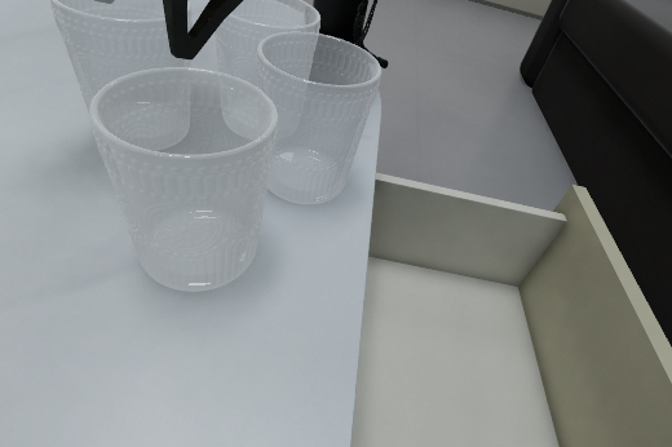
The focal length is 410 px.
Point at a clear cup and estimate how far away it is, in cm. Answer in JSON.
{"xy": [325, 76], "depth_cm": 30.2}
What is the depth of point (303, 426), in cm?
19.1
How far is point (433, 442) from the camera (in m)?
0.354
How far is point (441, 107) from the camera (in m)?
1.337
